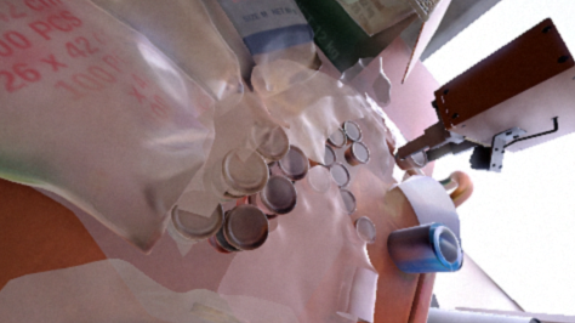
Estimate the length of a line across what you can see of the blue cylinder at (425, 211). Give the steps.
Actual size ~ 16.2 cm
Endpoints: (425, 176), (425, 272)
Apparent size = 272 - 176 = 96 px
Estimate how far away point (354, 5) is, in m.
0.381
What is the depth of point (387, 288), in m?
0.369
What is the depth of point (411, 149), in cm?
30.8
